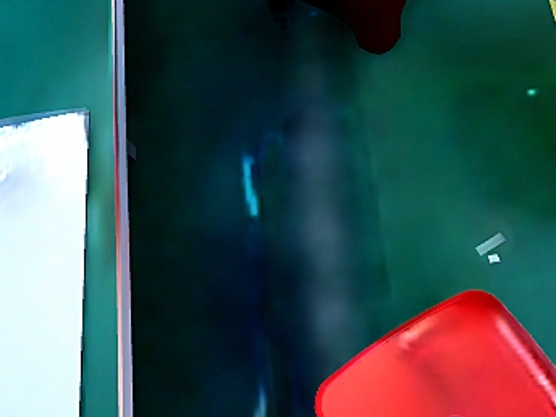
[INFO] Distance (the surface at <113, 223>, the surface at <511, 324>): 0.50m
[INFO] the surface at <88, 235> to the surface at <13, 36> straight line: 0.26m
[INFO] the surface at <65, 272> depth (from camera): 0.54m
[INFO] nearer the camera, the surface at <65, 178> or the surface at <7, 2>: The surface at <65, 178>
